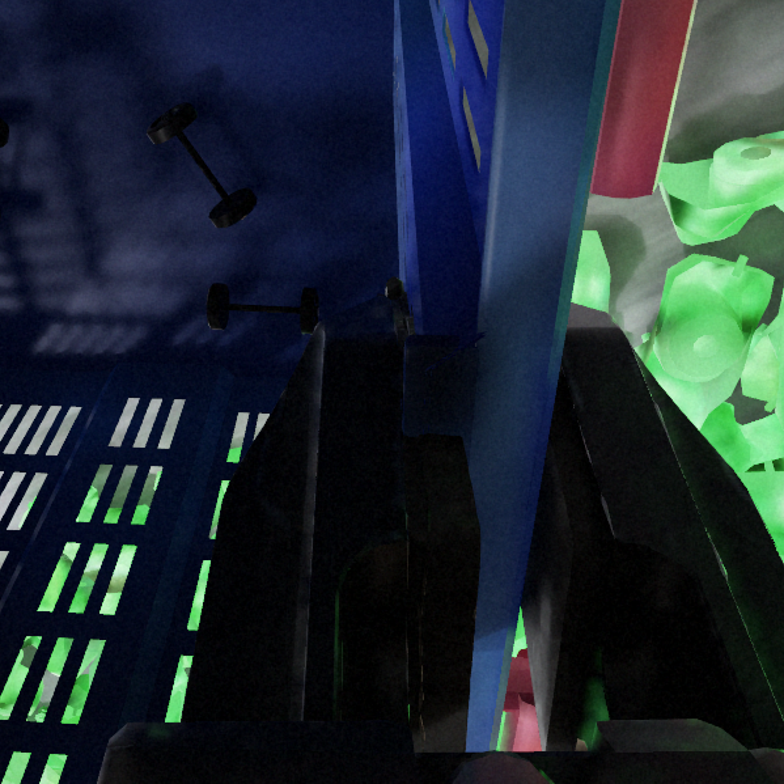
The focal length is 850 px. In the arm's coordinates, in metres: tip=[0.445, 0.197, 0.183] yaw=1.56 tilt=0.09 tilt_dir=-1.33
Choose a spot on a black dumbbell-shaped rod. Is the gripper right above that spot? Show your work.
Black dumbbell-shaped rod: pixel (215, 312)
Spot straight below the gripper: (457, 13)
Offset right in the image ≈ -0.058 m
Offset up in the image ≈ -0.064 m
Image right, in the arm's axes = (cos(yaw), sin(yaw)) = (cos(1.56), sin(1.56)) = (0.011, 1.000)
Image up, in the arm's axes = (-sin(yaw), cos(yaw)) = (-1.000, 0.011)
Move = offset right × image right + offset up × image up = -0.058 × (0.011, 1.000) + (-0.064) × (-1.000, 0.011) = (0.063, -0.059) m
Target = tip + move = (0.445, 0.197) + (0.063, -0.059) = (0.508, 0.138) m
Length of the move = √(0.063² + (-0.059)²) = 0.086 m
Lined up (within 0.02 m)? 0.086 ≥ 0.02, so no
